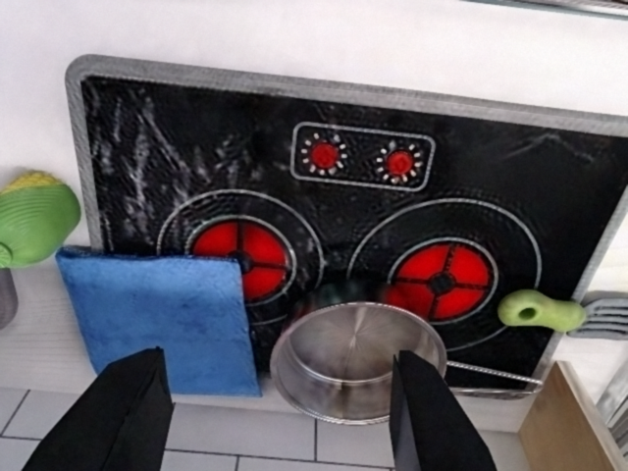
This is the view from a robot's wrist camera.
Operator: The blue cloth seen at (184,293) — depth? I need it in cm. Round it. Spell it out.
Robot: Twenty-eight centimetres
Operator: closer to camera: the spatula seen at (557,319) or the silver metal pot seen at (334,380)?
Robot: The spatula
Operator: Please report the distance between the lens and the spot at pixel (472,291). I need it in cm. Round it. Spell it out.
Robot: Twenty-eight centimetres
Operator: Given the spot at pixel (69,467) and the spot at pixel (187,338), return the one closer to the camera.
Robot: The spot at pixel (69,467)
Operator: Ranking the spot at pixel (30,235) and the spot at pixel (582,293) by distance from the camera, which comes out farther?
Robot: The spot at pixel (582,293)
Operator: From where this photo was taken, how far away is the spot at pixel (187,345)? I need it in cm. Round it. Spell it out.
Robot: Thirty centimetres
